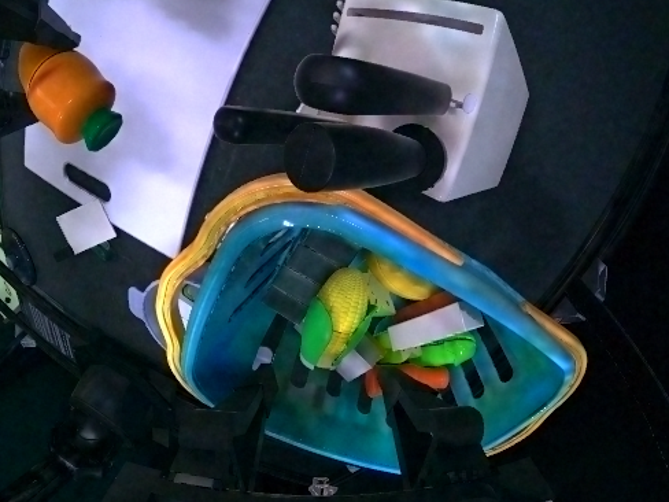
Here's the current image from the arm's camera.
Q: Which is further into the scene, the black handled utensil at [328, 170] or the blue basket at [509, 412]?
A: The blue basket
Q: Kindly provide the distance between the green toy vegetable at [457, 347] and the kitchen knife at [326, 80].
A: 23.7cm
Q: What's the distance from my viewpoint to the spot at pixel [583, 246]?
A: 23.5cm
